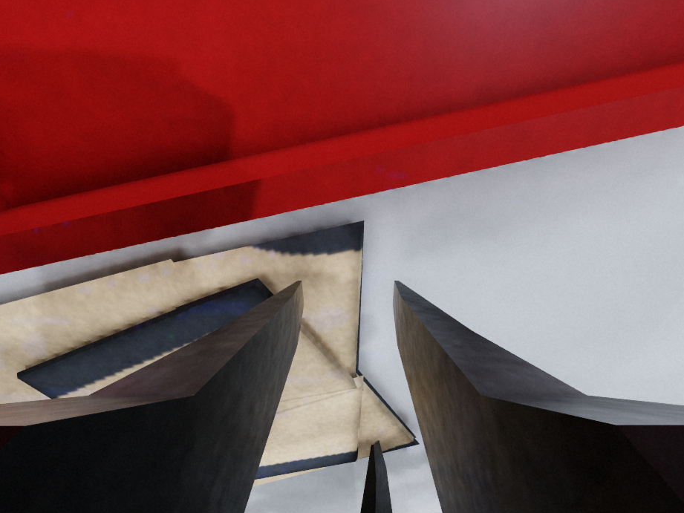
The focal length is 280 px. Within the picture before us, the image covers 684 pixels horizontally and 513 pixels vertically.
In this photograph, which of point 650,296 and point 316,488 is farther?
point 316,488

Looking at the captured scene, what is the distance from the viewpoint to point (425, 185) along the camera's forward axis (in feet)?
0.325

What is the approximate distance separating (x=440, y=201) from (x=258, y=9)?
77mm

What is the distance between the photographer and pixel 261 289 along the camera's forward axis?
10.2cm

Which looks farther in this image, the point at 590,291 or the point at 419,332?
the point at 590,291

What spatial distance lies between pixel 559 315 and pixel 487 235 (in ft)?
0.231

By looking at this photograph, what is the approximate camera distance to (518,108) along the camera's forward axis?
66 mm

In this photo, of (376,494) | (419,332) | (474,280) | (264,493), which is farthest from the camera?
(264,493)

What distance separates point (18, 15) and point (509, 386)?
130mm

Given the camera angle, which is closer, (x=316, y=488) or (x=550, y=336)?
(x=550, y=336)

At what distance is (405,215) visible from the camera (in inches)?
4.12

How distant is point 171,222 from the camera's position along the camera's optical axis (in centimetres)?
6.0

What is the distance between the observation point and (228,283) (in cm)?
10.5

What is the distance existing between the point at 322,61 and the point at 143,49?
0.147 ft

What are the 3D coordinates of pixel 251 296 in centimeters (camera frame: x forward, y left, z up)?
(10.3, 3.2, -1.5)

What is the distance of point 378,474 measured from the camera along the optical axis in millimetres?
151

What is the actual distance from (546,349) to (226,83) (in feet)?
0.629

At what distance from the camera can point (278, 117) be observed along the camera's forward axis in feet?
0.270

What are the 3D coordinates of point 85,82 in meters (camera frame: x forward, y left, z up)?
(0.076, 0.066, 0.045)

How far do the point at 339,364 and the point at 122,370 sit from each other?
0.088m

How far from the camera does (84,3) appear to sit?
0.225ft

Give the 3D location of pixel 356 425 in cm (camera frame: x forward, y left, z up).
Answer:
(15.0, -0.8, -9.2)

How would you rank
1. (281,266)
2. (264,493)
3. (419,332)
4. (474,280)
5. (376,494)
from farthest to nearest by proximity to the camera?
(264,493) → (376,494) → (474,280) → (281,266) → (419,332)
